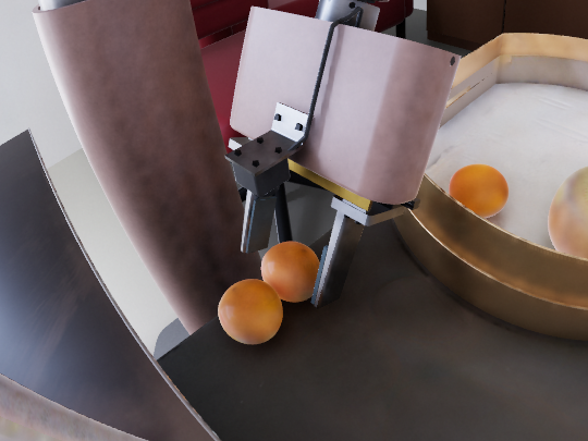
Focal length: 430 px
Estimate how far from the lens the orange mandarin at x=292, y=272 is. (Unit: mm) Digits only.
Answer:
284
Could you tell me how far apart the orange mandarin at x=292, y=272 and the surface at x=382, y=180 really are in mm? Digits only.
Answer:
103
Guess how far the surface at x=229, y=25 is from the lens. (Unit: mm) Digits only.
Answer:
1193
Estimate the camera's range to the surface at x=366, y=119. (Unit: mm) Digits only.
Answer:
204
The surface at x=464, y=352 is further than the surface at x=58, y=284 by how much in mm? Digits only.
Answer:
74
How much further from the lens than the surface at x=554, y=391 is the surface at x=502, y=109 in mm? Digits only.
Answer:
196
Need depth of the surface at x=382, y=180 from the camera. (Unit: mm) Digits only.
Answer:
209
Estimate how far the surface at x=502, y=109 lies from the surface at x=554, y=391 in the physical scene. (Unit: mm) Digits only.
Answer:
312
